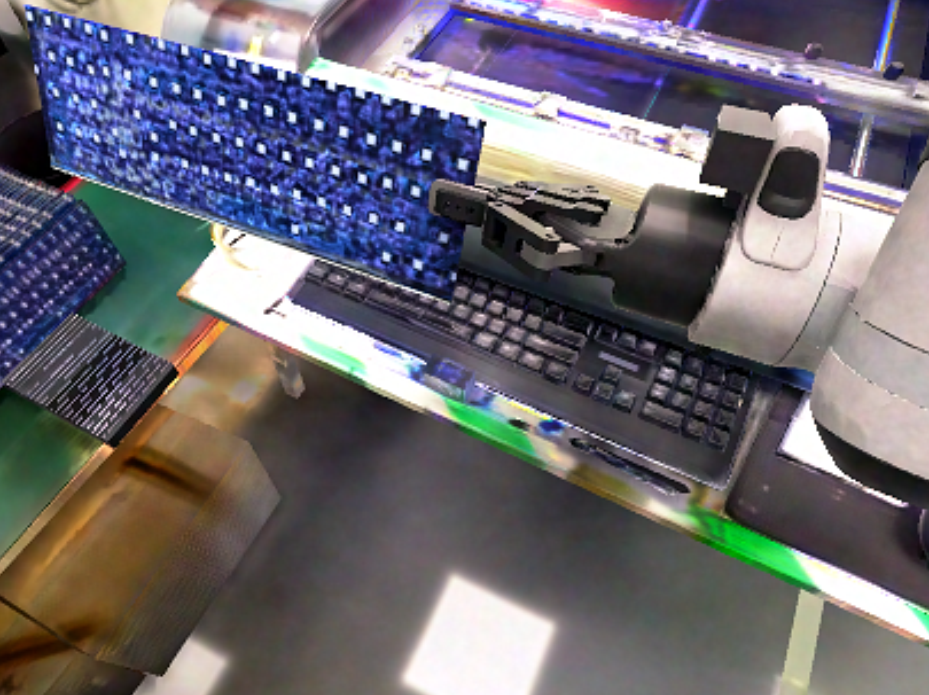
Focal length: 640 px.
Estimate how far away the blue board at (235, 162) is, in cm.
48.5
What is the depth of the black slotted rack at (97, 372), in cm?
90.5
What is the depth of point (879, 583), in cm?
48.5
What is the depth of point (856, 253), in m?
0.310
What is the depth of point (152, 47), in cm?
45.1
